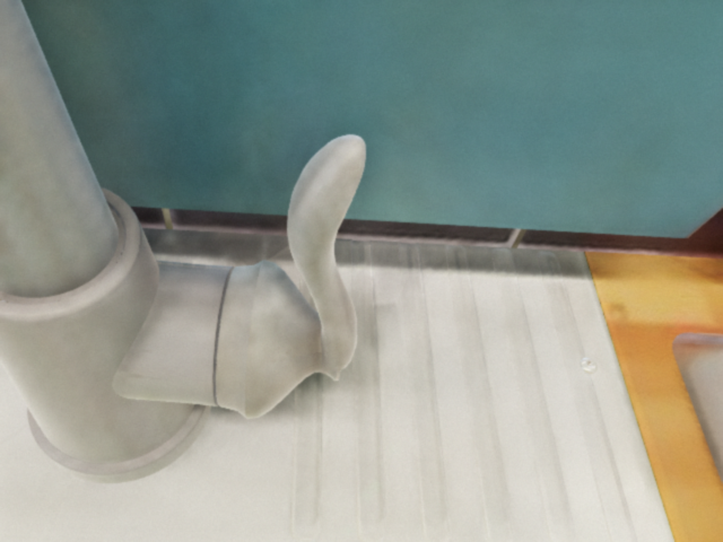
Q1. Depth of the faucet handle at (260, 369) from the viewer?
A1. 12.3 cm

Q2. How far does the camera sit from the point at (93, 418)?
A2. 13.3 cm

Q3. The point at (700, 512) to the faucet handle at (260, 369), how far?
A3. 14.3 cm

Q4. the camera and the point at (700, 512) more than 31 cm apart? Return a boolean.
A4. false

